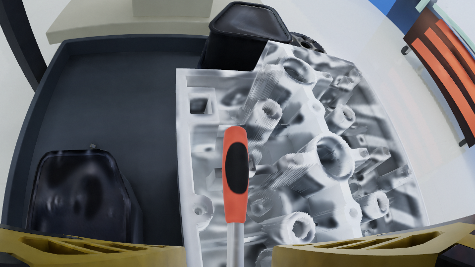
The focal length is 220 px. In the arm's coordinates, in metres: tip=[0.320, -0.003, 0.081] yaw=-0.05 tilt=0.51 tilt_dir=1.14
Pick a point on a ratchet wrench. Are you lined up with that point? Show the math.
Ratchet wrench: at (233, 195)
Where the gripper would land: (203, 258)
Gap right in the image ≈ 0.008 m
Gap up in the image ≈ 0.032 m
Image right, in the arm's axes = (cos(yaw), sin(yaw)) = (cos(-0.05), sin(-0.05)) = (0.999, -0.050)
Image up, in the arm's axes = (-sin(yaw), cos(yaw)) = (0.050, 0.999)
Move = gap right * image right + gap up * image up = 0.008 * (0.999, -0.050) + 0.032 * (0.050, 0.999) = (0.010, 0.032) m
Goal = tip + move = (0.320, -0.003) + (0.010, 0.032) = (0.330, 0.029) m
Length of the move = sqrt(0.010^2 + 0.032^2) = 0.034 m
Lined up (within 0.02 m)? 0.034 >= 0.02, so no
